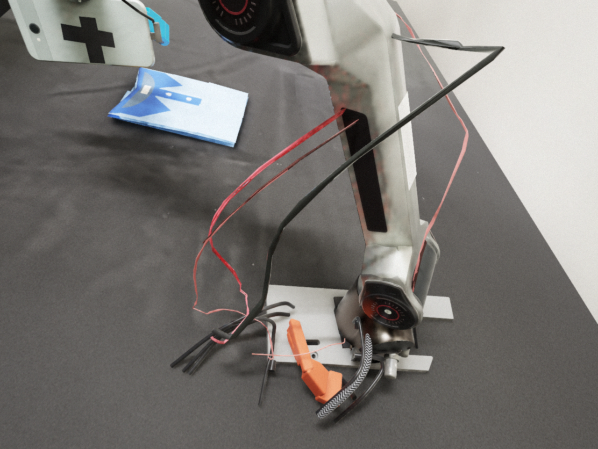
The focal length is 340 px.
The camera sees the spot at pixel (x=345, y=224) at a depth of 562 millimeters.
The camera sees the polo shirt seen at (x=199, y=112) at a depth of 614 millimeters.
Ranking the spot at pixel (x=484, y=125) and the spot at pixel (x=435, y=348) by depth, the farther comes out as the spot at pixel (x=484, y=125).
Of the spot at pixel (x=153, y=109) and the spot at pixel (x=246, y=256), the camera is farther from the spot at pixel (x=153, y=109).
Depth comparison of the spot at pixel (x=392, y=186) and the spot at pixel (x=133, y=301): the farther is the spot at pixel (x=133, y=301).
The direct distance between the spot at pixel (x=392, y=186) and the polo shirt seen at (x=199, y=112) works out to 466 millimeters.
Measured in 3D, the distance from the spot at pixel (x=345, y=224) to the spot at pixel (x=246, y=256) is 178 millimeters.
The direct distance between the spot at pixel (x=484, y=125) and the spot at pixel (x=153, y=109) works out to 758 millimeters.
